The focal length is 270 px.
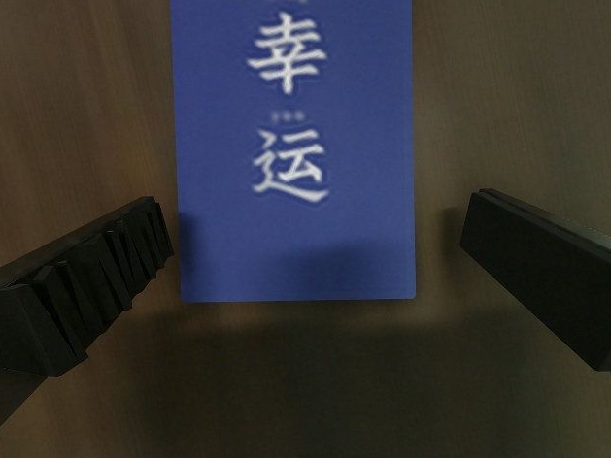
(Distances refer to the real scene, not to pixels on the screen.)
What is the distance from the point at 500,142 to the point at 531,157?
14 mm

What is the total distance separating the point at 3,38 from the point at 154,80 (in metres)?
0.062

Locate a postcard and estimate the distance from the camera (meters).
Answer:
[335,181], 0.104 meters

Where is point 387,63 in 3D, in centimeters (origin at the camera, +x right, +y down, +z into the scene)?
(3.1, -6.4, 10.2)

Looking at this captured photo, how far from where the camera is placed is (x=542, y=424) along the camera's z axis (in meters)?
0.110

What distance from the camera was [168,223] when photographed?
4.24 inches

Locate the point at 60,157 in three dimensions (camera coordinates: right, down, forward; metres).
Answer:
(-0.098, -0.029, 0.107)

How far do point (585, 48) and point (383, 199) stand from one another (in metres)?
0.098

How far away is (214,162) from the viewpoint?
10.5cm

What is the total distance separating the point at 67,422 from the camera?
113mm

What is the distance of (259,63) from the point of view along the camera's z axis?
10.3cm

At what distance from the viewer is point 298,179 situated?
10.4cm

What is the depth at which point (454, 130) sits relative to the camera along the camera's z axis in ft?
0.342

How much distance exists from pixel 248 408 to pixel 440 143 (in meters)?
0.133

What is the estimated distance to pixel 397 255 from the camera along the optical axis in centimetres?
10.4
